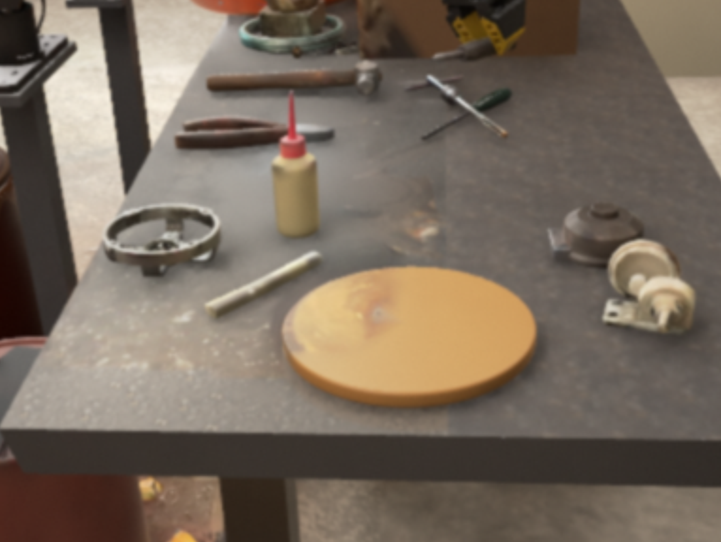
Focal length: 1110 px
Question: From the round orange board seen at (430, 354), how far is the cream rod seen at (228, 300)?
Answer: About 0.2 m.

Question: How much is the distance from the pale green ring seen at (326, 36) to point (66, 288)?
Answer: About 0.5 m.

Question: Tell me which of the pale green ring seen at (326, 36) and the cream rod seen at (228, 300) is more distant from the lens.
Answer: The pale green ring.

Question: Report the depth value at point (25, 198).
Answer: About 1.3 m.

